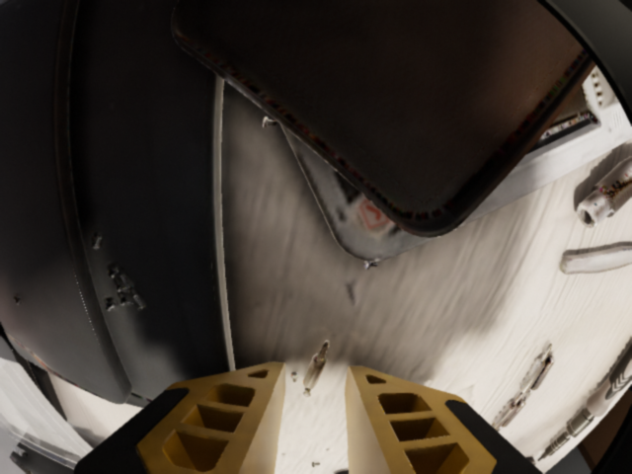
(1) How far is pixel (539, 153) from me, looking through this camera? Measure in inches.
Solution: 2.2 in
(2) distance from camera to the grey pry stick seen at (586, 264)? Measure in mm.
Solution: 70 mm
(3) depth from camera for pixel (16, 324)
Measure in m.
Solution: 0.072 m
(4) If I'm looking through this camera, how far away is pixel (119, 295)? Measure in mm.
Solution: 71 mm
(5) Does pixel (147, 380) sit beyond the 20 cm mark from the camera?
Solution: nope
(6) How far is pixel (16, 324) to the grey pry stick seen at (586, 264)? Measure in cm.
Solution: 21.4 cm
